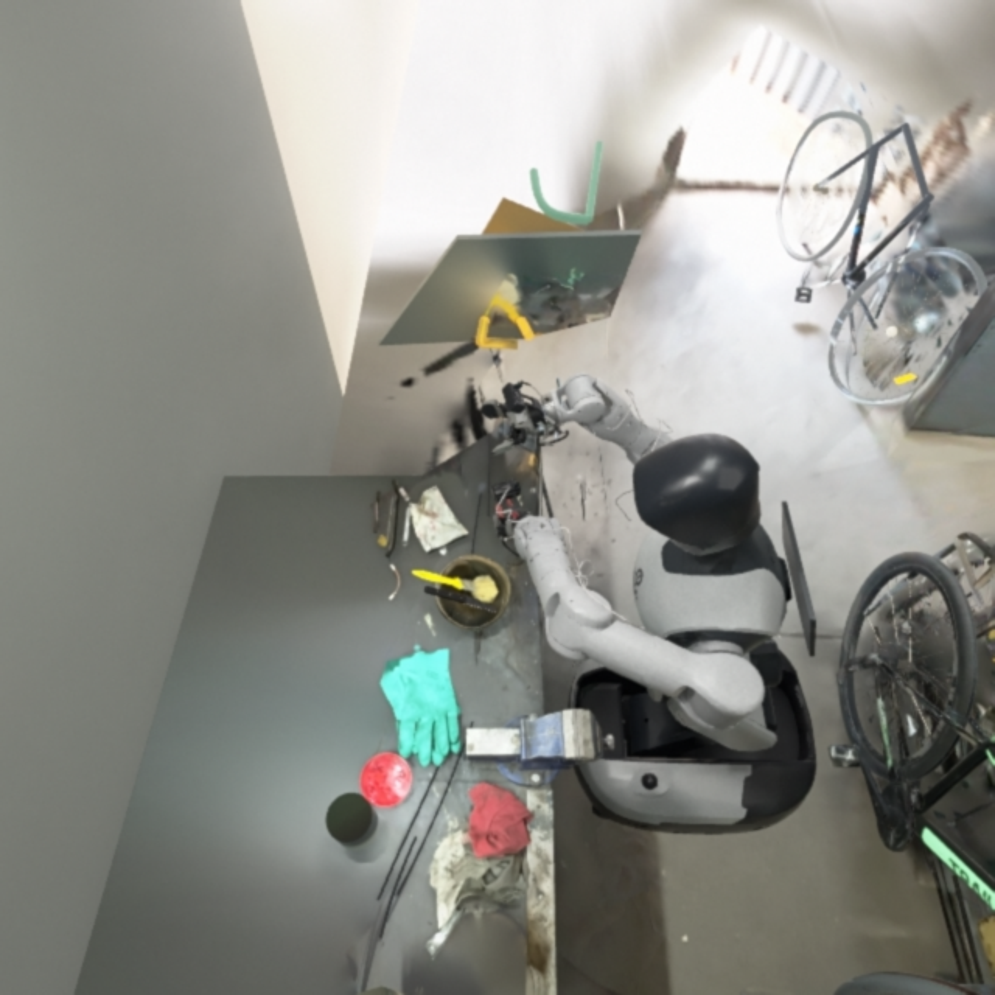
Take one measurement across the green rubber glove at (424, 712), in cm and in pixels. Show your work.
Physical span ≈ 25.8 cm
Edges: (411, 654), (437, 766)
Span in the image = √((437 − 411)² + (766 − 654)²) = 115 px
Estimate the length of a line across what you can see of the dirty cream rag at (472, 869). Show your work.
Physical span ≈ 17.6 cm
Edges: (430, 883), (517, 856)
Span in the image = √((517 − 430)² + (883 − 856)²) = 91 px
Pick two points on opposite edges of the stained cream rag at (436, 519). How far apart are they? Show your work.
Physical span ≈ 10.7 cm
Edges: (416, 533), (450, 510)
Span in the image = √((450 − 416)² + (533 − 510)²) = 41 px
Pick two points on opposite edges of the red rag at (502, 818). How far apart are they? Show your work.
Physical span ≈ 12.1 cm
Edges: (469, 820), (528, 817)
Span in the image = √((528 − 469)² + (820 − 817)²) = 59 px
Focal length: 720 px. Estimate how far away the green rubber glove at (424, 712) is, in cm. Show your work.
Depth = focal length × physical span ÷ span in the image = 720 × 25.8 ÷ 115 = 161.5 cm
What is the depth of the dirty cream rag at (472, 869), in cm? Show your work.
Depth = focal length × physical span ÷ span in the image = 720 × 17.6 ÷ 91 = 139.3 cm
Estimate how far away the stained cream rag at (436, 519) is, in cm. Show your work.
Depth = focal length × physical span ÷ span in the image = 720 × 10.7 ÷ 41 = 187.9 cm
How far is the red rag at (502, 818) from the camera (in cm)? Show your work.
Depth = focal length × physical span ÷ span in the image = 720 × 12.1 ÷ 59 = 147.7 cm
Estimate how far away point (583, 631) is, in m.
1.318
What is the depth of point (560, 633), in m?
1.343
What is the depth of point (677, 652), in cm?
131.3
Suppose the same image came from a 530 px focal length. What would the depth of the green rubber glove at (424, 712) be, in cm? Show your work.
Depth = focal length × physical span ÷ span in the image = 530 × 25.8 ÷ 115 = 118.9 cm
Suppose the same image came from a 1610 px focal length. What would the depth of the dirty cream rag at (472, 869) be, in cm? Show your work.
Depth = focal length × physical span ÷ span in the image = 1610 × 17.6 ÷ 91 = 311.4 cm
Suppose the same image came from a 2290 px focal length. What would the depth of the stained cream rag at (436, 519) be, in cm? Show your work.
Depth = focal length × physical span ÷ span in the image = 2290 × 10.7 ÷ 41 = 597.6 cm
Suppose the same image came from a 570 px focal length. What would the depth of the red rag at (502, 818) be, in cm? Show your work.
Depth = focal length × physical span ÷ span in the image = 570 × 12.1 ÷ 59 = 116.9 cm
